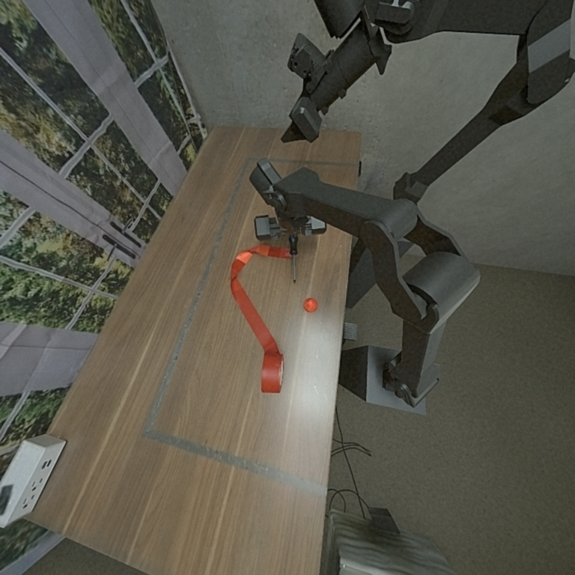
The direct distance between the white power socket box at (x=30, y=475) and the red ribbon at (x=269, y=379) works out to 59 centimeters.
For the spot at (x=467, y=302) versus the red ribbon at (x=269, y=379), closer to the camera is the red ribbon at (x=269, y=379).
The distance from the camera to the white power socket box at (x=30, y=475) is 42 centimeters.
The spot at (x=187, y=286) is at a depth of 62 centimeters.
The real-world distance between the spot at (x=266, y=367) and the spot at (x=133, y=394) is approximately 40 centimeters.
